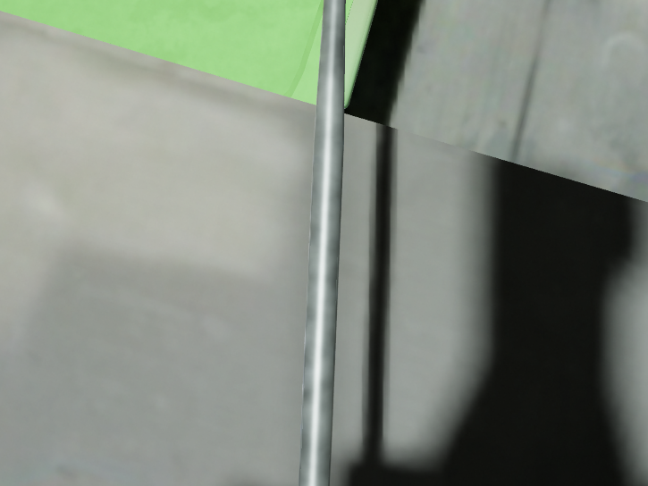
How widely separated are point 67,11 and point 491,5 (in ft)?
0.701

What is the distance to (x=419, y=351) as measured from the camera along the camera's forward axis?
142 mm

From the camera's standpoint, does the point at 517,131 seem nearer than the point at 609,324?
No

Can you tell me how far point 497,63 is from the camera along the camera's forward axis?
351mm

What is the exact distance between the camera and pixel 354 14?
26.2cm

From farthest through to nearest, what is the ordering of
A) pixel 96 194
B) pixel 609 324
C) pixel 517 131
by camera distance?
pixel 517 131 → pixel 96 194 → pixel 609 324

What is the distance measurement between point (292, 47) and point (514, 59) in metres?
0.107

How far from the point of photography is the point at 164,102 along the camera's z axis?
154 millimetres

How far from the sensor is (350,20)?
0.263 metres

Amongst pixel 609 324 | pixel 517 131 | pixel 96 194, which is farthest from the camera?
pixel 517 131

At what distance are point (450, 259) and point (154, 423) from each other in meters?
0.067

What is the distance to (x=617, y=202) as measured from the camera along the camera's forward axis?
13.6cm

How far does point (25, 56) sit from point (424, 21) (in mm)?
238

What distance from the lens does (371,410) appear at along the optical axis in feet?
0.469

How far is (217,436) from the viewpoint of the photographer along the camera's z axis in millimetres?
149

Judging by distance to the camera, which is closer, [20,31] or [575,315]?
[575,315]

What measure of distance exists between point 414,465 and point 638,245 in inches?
2.32

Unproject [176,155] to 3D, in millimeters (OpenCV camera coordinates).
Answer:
(-30, -18, 153)

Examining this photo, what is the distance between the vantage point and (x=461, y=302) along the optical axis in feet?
0.462

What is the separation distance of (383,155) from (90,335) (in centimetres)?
7.0

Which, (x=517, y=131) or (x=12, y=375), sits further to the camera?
(x=517, y=131)

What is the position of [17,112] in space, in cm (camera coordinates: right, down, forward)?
(-6.4, -2.8, 16.0)

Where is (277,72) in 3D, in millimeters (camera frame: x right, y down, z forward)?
(-22, -83, 362)
